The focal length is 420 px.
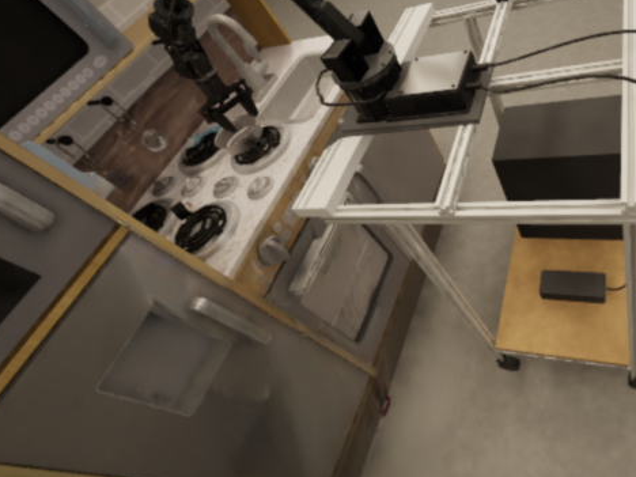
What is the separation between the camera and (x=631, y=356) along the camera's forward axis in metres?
0.656

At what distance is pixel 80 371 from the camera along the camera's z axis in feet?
2.157

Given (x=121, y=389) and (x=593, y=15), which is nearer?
(x=121, y=389)

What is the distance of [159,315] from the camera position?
77.0 centimetres

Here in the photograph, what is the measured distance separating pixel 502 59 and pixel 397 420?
146.4 cm

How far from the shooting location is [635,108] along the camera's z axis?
0.385m

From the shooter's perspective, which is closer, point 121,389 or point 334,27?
point 334,27

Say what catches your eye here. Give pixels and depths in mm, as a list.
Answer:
- oven door (359, 279): 1069 mm
- silver metal pan (226, 140): 994 mm
- grey door (256, 400): 855 mm

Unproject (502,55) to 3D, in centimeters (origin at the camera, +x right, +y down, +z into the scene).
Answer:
(79.9, -81.0, 165.2)

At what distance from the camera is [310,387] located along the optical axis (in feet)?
3.123

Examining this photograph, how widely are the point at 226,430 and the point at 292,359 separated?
0.156 meters

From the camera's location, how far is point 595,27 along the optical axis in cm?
142.4

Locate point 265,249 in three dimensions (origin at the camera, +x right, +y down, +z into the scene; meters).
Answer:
(-0.070, 0.014, 0.822)

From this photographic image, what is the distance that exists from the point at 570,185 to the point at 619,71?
320mm

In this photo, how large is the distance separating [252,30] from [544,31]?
4.040 feet

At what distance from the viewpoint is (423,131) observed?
1219 mm

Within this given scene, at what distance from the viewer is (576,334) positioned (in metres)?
0.780

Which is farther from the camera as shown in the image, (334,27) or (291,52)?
(291,52)
